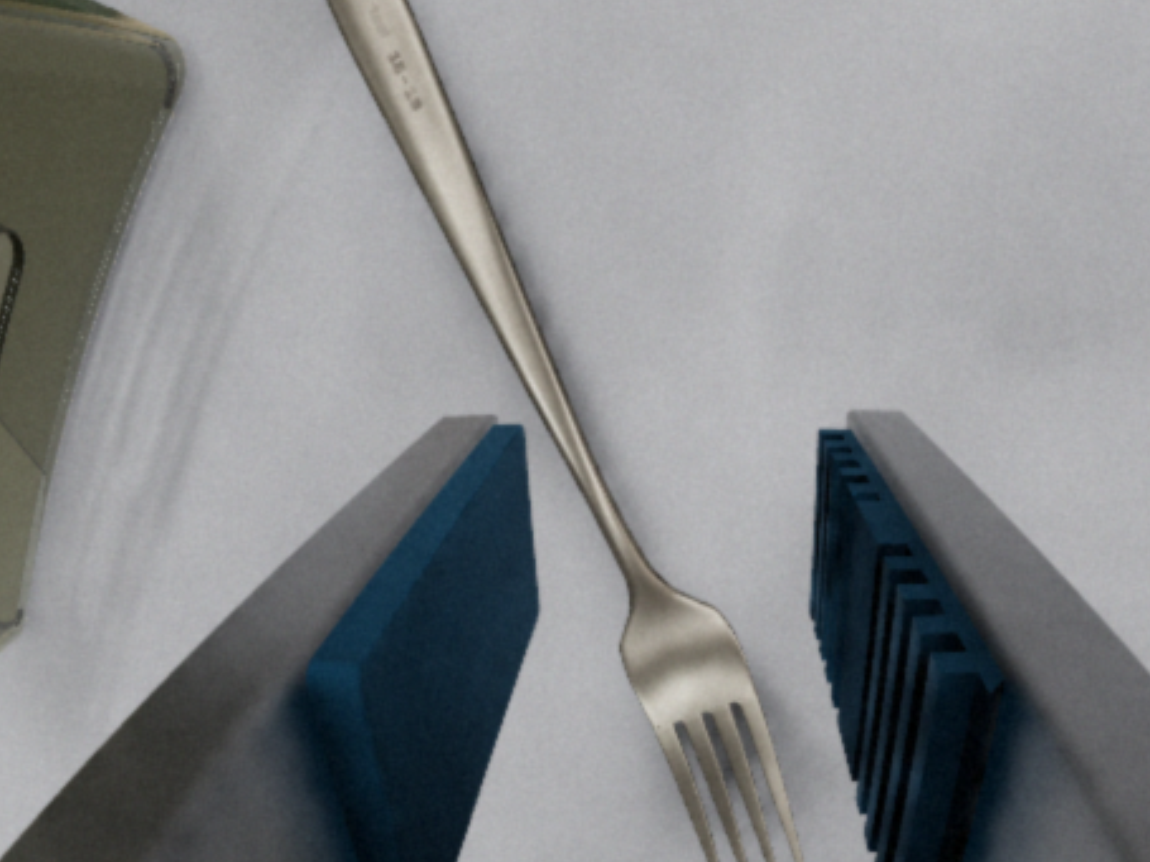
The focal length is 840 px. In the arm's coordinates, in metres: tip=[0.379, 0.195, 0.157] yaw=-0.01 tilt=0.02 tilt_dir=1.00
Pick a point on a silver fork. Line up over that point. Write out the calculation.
Silver fork: pixel (683, 645)
Spot straight below the gripper: (676, 385)
Error right in the image: about 0.001 m
Error up in the image: about -0.052 m
Image right, in the arm's axes = (cos(yaw), sin(yaw)) = (cos(-0.01), sin(-0.01)) = (1.000, -0.010)
Image up, in the arm's axes = (-sin(yaw), cos(yaw)) = (0.010, 1.000)
Move = error right * image right + error up * image up = 0.001 * (1.000, -0.010) + (-0.052) * (0.010, 1.000) = (0.000, -0.052) m
Target = tip + move = (0.379, 0.195) + (0.000, -0.052) = (0.379, 0.143) m
Length of the move = sqrt(0.000^2 + (-0.052)^2) = 0.052 m
Lined up already (within 0.02 m)? 0.052 >= 0.02, so no
